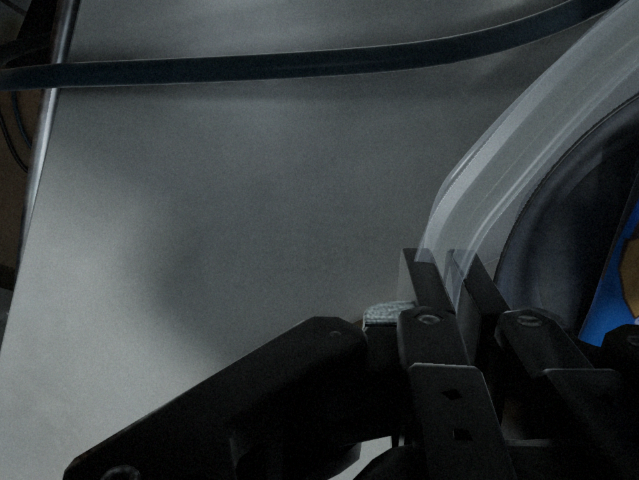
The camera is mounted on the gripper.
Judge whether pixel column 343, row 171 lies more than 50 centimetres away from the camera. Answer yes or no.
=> no
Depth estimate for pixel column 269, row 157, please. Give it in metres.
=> approx. 0.25 metres
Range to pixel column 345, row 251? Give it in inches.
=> approx. 10 inches
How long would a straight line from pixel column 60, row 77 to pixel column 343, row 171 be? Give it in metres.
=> approx. 0.11 metres
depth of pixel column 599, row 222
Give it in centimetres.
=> approx. 20 centimetres
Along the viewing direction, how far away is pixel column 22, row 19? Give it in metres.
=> approx. 1.06 metres
